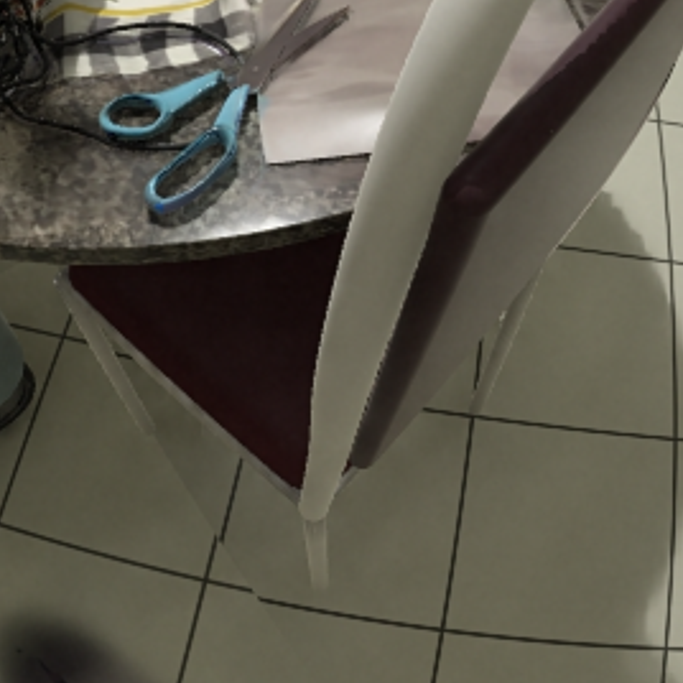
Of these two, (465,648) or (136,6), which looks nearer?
(136,6)

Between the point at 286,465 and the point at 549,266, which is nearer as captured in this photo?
the point at 286,465

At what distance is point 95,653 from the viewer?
1083 millimetres

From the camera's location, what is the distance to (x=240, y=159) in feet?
1.620

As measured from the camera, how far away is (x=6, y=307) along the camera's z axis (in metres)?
1.320

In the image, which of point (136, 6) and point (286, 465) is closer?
point (136, 6)

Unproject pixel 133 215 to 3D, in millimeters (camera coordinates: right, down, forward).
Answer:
(-124, -74, 475)

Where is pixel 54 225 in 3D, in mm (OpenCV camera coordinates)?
(-173, -66, 471)

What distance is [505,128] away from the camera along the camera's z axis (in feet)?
0.787

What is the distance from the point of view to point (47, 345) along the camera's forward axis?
1.291 meters

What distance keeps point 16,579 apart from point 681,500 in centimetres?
99.1

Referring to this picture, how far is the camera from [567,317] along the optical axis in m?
1.322

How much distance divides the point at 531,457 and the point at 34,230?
3.012 feet

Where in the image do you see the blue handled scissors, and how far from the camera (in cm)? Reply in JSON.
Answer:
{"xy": [230, 118], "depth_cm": 49.1}

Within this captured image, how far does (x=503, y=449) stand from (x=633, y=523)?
231 mm

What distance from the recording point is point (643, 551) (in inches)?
45.33

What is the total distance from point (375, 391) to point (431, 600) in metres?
0.808

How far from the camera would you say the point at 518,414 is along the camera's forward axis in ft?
4.101
